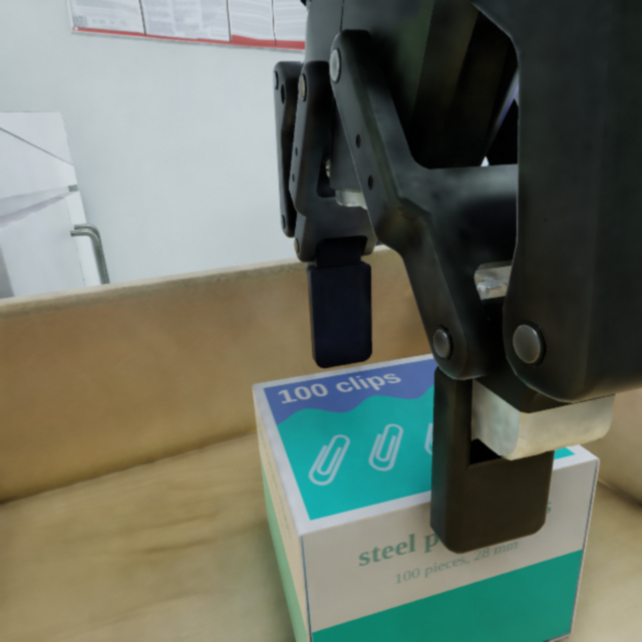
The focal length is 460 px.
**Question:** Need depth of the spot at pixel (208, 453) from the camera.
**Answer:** 0.216 m

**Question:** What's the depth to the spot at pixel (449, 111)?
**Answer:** 0.080 m

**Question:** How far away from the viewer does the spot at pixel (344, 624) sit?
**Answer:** 0.101 m

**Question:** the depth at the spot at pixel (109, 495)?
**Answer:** 0.192 m

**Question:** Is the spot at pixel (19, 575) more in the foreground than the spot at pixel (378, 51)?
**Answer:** no

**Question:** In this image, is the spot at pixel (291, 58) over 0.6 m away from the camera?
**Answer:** yes

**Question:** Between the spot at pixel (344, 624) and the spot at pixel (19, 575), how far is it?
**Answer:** 0.122 m

